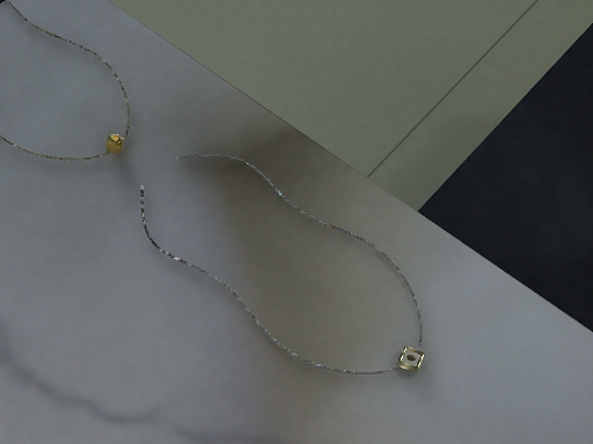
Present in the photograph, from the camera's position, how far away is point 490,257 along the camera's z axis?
3.851 feet

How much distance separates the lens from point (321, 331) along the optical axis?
23.29 inches

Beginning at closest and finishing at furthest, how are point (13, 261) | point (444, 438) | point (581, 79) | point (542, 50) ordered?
point (444, 438) < point (13, 261) < point (581, 79) < point (542, 50)

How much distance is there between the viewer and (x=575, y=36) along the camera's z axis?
161.5 cm

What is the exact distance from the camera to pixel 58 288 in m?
0.607

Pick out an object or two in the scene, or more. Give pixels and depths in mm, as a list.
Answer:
- silver necklace [409, 362]: 578 mm

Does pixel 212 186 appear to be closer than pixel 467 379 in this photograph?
No

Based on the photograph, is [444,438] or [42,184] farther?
[42,184]

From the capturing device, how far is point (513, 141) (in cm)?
123.6

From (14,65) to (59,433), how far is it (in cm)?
20.8

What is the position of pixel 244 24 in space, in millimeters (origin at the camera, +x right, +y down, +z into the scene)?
(-66, -251, 1642)

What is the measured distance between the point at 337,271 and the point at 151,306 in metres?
0.089

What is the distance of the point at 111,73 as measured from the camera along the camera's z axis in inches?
26.38

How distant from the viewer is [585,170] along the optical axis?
1217mm

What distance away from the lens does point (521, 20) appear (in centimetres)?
163.0

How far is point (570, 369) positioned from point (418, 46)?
42.36 inches

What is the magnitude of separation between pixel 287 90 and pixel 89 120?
94.3 centimetres

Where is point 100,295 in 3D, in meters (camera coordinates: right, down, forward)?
(-0.092, 0.034, 0.605)
